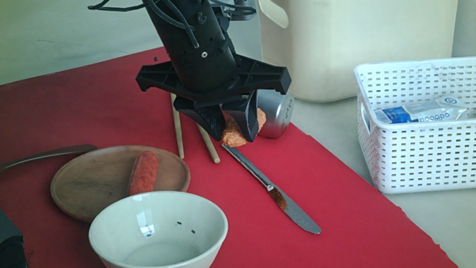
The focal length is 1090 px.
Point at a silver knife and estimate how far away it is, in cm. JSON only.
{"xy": [299, 216], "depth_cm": 110.9}
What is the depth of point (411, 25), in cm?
132.6
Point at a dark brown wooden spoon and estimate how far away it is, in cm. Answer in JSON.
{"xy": [8, 166], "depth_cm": 119.8}
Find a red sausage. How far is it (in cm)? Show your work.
Pixel: (142, 167)
Endpoints: (132, 172), (155, 177)
Span in pixels = sqrt((155 - 132)^2 + (177 - 172)^2) = 24 px
Actual span ≈ 2.5 cm
Depth = focal length * actual span / span in pixels = 1090 * 2.5 / 24 = 113.5 cm
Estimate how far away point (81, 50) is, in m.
1.507
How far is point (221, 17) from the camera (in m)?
1.057
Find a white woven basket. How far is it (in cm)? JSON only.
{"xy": [440, 177], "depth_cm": 114.3}
